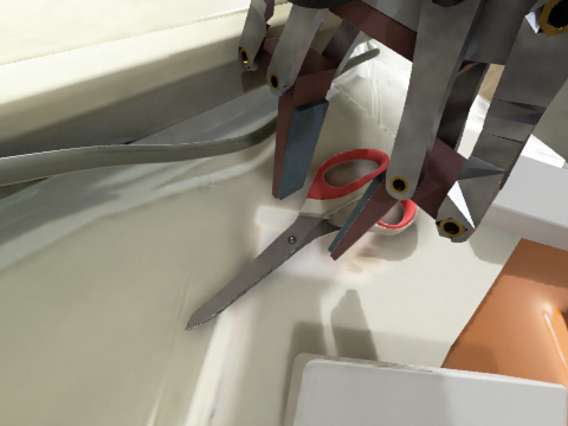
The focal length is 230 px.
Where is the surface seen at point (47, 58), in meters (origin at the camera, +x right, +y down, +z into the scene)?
(-0.066, -0.044, 0.076)

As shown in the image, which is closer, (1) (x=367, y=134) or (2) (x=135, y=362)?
(2) (x=135, y=362)

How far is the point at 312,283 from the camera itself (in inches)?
5.48

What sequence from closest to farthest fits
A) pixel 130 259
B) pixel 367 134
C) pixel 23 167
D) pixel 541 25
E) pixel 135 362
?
pixel 541 25 < pixel 23 167 < pixel 135 362 < pixel 130 259 < pixel 367 134

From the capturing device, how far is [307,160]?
12.7 cm

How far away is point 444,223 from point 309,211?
0.092 m

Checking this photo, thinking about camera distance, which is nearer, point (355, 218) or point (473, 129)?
point (355, 218)

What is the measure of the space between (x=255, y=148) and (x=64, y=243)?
4.83 inches

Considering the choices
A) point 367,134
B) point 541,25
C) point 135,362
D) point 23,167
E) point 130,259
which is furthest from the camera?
point 367,134

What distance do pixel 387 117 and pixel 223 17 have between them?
0.173 m

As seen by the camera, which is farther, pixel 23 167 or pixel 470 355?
pixel 470 355

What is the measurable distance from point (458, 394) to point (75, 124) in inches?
6.88

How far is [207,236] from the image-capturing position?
5.78 inches

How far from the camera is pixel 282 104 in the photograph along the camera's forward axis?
0.097m

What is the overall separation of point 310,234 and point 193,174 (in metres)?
0.089

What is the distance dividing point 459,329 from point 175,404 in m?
0.156

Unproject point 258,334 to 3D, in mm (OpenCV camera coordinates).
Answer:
(-12, 64, 126)

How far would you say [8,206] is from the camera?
5.86 inches

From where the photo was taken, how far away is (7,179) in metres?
0.072

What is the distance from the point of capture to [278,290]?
5.35 inches

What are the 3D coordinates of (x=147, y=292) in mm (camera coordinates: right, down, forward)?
(-68, 41, 131)

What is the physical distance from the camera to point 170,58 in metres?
0.092

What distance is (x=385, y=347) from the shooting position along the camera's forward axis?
0.125 m
